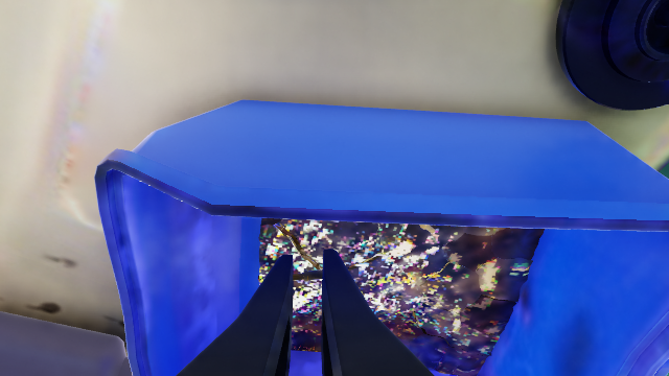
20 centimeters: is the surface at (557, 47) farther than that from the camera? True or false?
False
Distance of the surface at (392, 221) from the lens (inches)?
2.9
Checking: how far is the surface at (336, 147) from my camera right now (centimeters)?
10.1
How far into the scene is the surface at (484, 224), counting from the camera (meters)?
0.076
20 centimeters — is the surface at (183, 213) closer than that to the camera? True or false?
True
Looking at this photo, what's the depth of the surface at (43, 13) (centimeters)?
11.1
